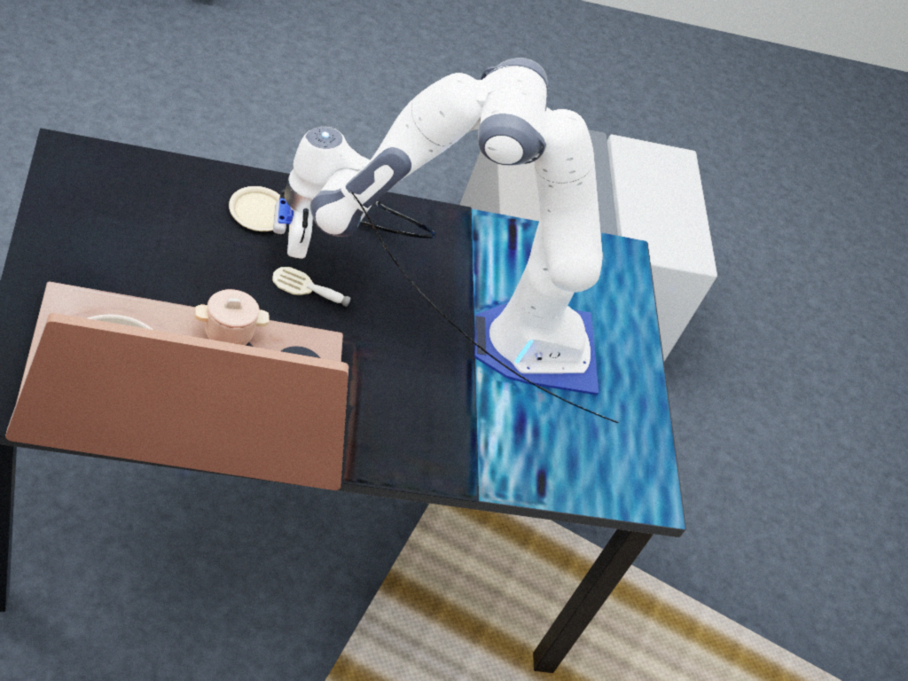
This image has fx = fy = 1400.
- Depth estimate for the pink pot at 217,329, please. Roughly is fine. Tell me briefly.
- Looks like 2.7 metres.
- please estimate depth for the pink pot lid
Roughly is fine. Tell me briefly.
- Approximately 2.7 metres.
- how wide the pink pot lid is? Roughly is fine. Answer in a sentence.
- It measures about 0.1 metres.
